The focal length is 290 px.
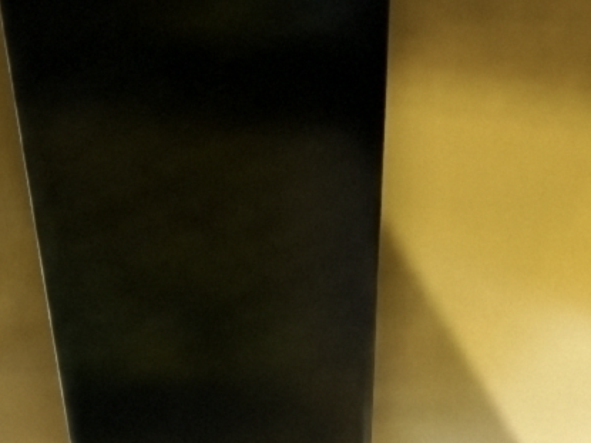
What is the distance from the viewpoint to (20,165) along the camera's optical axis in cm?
6.5

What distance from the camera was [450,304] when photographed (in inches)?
3.07

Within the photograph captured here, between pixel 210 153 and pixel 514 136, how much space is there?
75 millimetres

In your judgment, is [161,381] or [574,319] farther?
[574,319]

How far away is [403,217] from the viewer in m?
0.074

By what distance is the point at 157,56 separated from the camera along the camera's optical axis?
0.047 meters

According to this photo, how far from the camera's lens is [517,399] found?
83mm

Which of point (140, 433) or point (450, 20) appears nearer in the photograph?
point (140, 433)

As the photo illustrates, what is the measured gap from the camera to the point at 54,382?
2.69 inches

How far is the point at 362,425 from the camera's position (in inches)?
2.21

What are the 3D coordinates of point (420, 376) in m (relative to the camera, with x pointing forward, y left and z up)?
(0.079, -0.037, -0.046)

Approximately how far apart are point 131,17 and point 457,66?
68 millimetres

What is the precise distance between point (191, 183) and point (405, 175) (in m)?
0.051

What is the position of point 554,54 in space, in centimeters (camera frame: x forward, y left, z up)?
(7.5, -6.2, 3.9)

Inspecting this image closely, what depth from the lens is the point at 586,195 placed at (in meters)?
0.079

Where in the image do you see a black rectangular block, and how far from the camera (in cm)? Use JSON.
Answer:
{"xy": [228, 175], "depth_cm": 5.0}

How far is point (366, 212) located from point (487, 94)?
49mm
